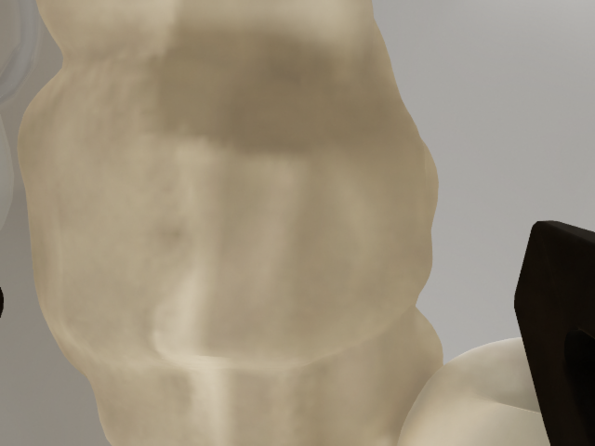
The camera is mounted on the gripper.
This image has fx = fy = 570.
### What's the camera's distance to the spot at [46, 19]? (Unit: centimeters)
That's 7.7 cm.

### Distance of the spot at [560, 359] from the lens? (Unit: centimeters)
The camera is 6.6 cm from the spot at [560, 359].

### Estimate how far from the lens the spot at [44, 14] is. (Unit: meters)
Roughly 0.077 m.

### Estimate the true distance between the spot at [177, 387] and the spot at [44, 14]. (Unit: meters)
Close to 0.059 m.

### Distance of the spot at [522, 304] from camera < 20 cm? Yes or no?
Yes.

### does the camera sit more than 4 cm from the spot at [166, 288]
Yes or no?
Yes.

